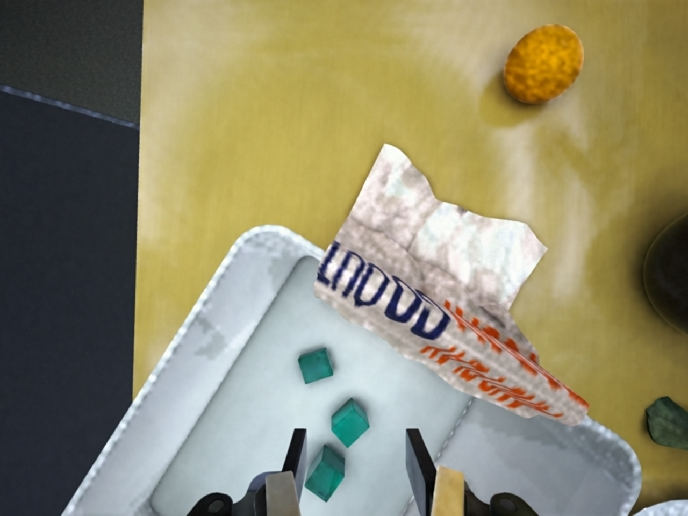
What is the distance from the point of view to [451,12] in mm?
338

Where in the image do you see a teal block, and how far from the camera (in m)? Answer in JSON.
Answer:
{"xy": [319, 361], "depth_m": 0.311}

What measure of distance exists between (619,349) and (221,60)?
597mm

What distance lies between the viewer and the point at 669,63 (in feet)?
1.08

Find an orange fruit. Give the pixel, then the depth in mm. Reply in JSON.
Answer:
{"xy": [537, 63], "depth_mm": 281}

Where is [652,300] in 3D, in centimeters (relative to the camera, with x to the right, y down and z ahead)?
(34.8, 4.8, 30.6)

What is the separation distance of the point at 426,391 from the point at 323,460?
0.445ft

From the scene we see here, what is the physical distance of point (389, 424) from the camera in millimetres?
319

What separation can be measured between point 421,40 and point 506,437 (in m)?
0.45

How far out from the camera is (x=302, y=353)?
324mm

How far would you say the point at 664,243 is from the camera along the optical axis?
0.951 feet

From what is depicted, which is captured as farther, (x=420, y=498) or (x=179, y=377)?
(x=179, y=377)

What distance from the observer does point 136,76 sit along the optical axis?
1.39 metres

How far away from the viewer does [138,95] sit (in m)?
1.39

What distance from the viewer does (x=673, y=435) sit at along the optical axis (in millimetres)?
298

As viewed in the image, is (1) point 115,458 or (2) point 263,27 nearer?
(1) point 115,458

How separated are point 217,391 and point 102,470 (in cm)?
15.3

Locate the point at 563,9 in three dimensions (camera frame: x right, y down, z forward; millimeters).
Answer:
(271, -306, 335)

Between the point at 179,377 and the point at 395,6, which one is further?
the point at 395,6
